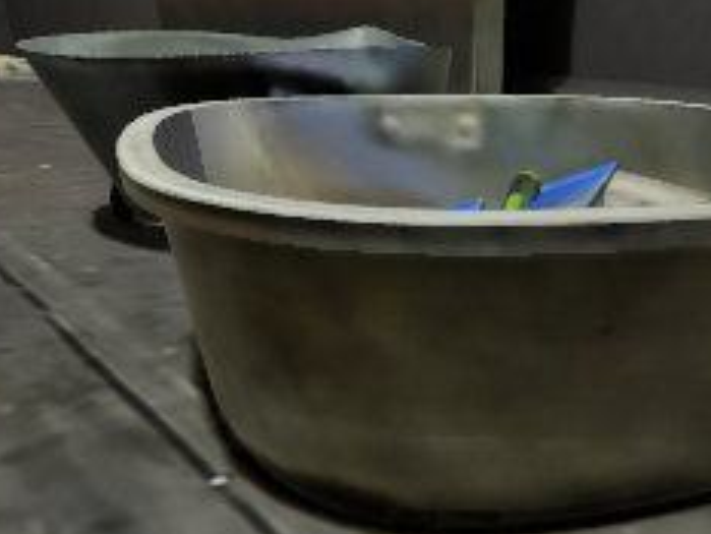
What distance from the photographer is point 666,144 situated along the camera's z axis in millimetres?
342

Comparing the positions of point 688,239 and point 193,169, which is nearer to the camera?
point 688,239

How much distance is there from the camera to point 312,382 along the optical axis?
0.159 m

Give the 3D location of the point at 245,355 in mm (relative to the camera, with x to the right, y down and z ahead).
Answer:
(-24, 19, 170)

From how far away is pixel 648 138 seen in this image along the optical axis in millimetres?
349

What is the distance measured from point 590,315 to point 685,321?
2.2cm

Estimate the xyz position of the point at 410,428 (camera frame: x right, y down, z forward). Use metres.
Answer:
(0.011, 0.033, 0.154)

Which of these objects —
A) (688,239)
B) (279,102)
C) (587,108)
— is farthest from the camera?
(587,108)

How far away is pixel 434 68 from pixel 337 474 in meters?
0.271

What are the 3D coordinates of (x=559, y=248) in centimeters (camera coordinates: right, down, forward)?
(3.5, -0.3, 12.9)

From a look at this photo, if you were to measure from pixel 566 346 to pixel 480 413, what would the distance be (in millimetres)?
22

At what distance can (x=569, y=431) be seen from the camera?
0.152m

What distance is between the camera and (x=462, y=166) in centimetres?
36.7

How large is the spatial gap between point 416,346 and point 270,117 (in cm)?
20.5

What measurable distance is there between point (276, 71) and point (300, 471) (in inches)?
8.16

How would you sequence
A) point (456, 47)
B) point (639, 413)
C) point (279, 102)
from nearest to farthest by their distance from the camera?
1. point (639, 413)
2. point (279, 102)
3. point (456, 47)

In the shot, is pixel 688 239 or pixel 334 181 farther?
pixel 334 181

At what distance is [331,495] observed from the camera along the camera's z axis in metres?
0.173

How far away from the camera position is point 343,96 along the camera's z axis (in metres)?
0.352

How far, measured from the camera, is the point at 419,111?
35.7 cm

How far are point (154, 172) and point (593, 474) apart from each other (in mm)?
115

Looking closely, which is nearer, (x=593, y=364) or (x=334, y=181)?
(x=593, y=364)

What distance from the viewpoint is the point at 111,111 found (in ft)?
1.184
